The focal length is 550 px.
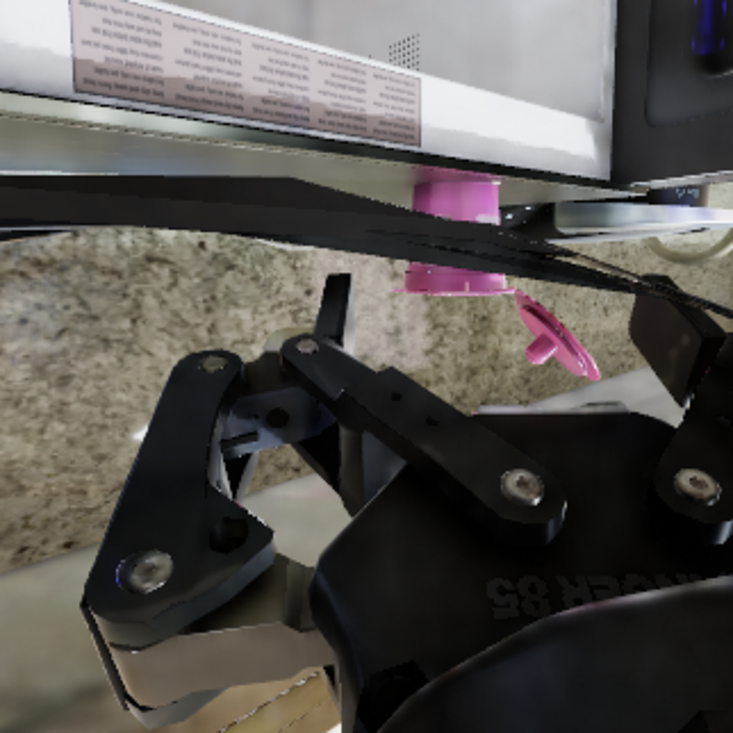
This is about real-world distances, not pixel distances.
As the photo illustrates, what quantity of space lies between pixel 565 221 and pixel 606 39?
0.185 m

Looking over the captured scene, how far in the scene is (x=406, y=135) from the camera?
0.579 feet

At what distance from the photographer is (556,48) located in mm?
260

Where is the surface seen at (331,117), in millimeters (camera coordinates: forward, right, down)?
(160, -10, -76)

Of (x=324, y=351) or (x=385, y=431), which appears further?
(x=324, y=351)

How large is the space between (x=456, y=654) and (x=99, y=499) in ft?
1.705

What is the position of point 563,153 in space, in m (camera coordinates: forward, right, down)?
(0.227, 0.087, -0.095)

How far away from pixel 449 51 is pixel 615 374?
2.968ft

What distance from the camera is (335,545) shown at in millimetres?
81

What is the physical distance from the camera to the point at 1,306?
0.444 m

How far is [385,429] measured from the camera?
92mm

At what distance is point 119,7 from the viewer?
124mm

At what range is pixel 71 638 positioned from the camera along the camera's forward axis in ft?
1.328

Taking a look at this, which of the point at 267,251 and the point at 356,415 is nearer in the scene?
the point at 356,415

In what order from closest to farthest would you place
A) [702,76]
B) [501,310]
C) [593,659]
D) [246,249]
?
[593,659], [702,76], [246,249], [501,310]

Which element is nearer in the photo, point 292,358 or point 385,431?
point 385,431

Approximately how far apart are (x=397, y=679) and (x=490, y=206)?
0.180 metres

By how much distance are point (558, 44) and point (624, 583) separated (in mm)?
276

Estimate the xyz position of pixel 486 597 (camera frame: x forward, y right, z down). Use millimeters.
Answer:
(72, 16, 29)

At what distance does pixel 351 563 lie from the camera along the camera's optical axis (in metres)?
0.078

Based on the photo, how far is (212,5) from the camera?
406 millimetres

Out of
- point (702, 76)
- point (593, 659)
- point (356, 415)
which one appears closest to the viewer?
point (593, 659)

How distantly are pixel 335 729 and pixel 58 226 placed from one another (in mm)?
330
